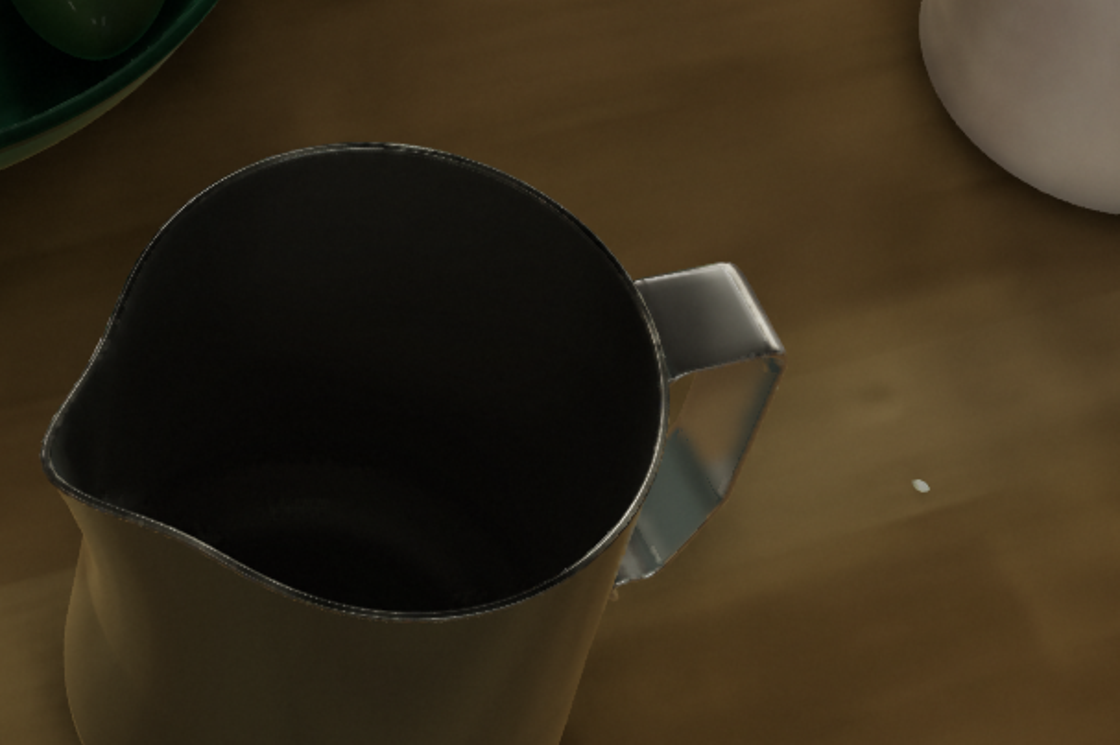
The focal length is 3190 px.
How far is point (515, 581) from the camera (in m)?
0.454
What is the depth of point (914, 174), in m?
0.512
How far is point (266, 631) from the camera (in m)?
0.366
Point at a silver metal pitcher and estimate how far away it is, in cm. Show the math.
Location: (381, 677)
Edge pixels: (87, 366), (595, 634)
Size in pixels = √((595 − 87)² + (634 − 366)²) = 574 px
Actual size ≈ 6.9 cm
Depth = focal length × actual size / size in pixels = 3190 × 6.9 / 574 = 38.3 cm
